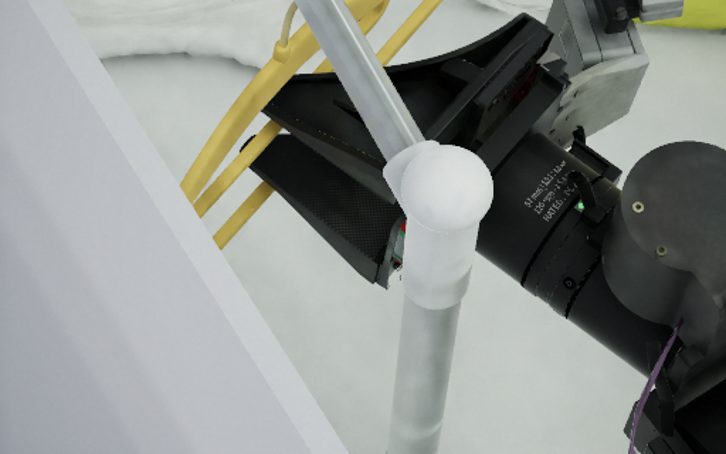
- What distance separates the yellow hanger at (265,82) from the camera?
A: 50 centimetres
B: 156 centimetres
C: 73 centimetres
D: 106 centimetres
- D: 106 centimetres
- What distance separates the clothes rack at (445,219) from the camera?
A: 93 centimetres
B: 172 centimetres
C: 50 centimetres
- A: 93 centimetres
- What distance separates the surface at (472,185) from the camera?
A: 52 centimetres
B: 93 centimetres
- B: 93 centimetres
- What distance separates the surface at (438,345) from the camera?
A: 104 centimetres
B: 184 centimetres
C: 33 centimetres
D: 59 centimetres
- A: 104 centimetres
- What distance separates the surface at (160,3) from the camera?
A: 151 centimetres
B: 101 centimetres
C: 45 centimetres
D: 68 centimetres
- A: 151 centimetres
